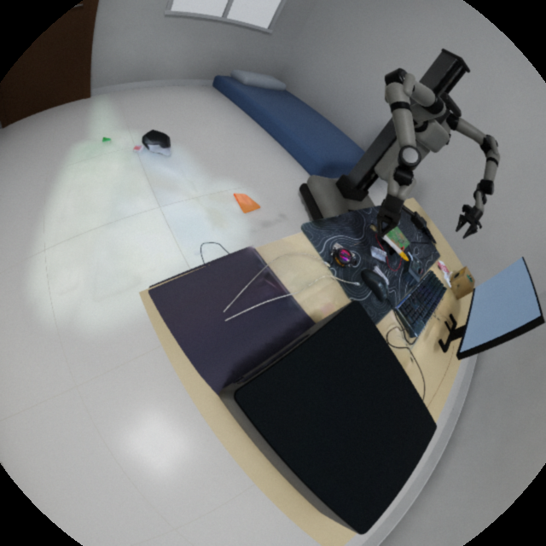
viewer distance to the surface at (374, 369) = 39cm
viewer distance to the black computer mouse located at (376, 284) = 69cm
viewer distance to the surface at (140, 212) = 92cm
